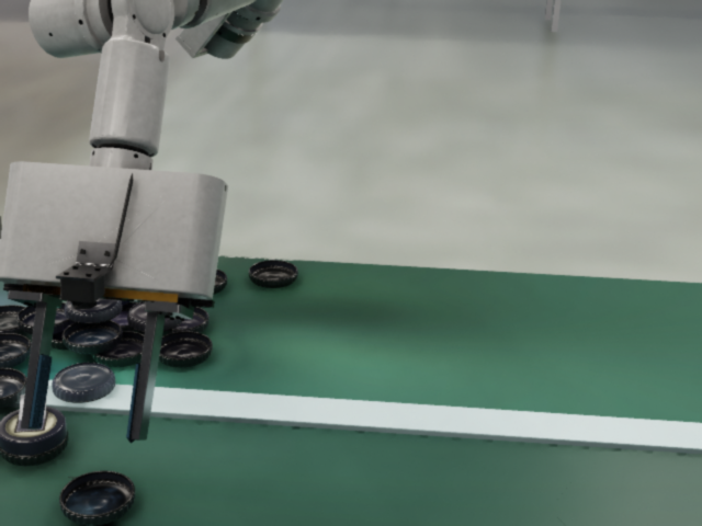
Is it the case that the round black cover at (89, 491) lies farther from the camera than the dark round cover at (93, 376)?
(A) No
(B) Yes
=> A
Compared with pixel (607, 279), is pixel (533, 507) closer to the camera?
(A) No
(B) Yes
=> B
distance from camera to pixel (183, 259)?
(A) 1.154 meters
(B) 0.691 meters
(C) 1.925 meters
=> B
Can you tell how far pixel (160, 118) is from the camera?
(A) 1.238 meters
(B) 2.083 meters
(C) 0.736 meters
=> C
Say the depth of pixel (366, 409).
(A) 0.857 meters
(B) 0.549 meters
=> A
